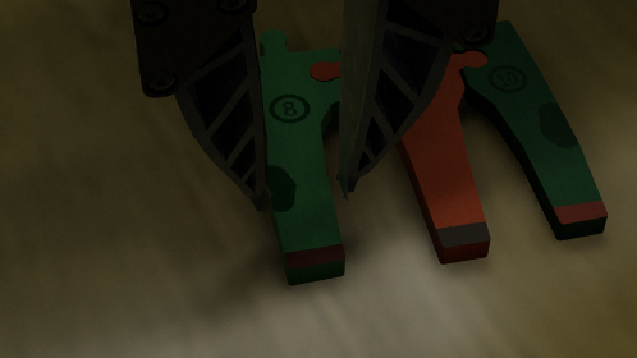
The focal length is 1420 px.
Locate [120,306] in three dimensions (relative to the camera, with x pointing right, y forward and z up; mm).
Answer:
(-45, 323, -29)

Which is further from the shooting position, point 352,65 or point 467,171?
point 467,171

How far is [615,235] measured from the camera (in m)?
0.34

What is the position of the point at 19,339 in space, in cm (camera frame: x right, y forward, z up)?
(-6.6, 31.6, -3.6)

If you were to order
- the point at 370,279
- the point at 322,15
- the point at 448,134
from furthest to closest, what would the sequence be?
the point at 322,15
the point at 448,134
the point at 370,279

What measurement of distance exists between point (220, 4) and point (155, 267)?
0.295 feet

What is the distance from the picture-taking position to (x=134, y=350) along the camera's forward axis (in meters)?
0.32

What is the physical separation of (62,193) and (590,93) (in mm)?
139

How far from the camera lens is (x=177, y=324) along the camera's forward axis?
12.60 inches

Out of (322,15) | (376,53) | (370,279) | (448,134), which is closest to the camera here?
(376,53)

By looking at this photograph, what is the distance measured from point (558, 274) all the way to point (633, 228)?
0.03 m

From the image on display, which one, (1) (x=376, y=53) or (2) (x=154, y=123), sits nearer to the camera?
(1) (x=376, y=53)

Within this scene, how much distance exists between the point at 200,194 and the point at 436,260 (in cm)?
6.0

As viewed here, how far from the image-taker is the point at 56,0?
0.39 metres

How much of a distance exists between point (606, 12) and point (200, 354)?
0.16 m

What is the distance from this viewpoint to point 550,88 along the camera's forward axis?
1.230 feet

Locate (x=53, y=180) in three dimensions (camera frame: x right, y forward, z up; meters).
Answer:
(-0.065, 0.349, 0.000)

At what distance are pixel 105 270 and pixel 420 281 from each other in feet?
0.24

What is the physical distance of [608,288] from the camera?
0.33 meters

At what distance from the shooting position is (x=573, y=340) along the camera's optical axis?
1.048 ft

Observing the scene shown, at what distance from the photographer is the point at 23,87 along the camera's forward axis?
37.1cm

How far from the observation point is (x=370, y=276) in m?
0.33

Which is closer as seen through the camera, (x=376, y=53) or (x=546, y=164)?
(x=376, y=53)
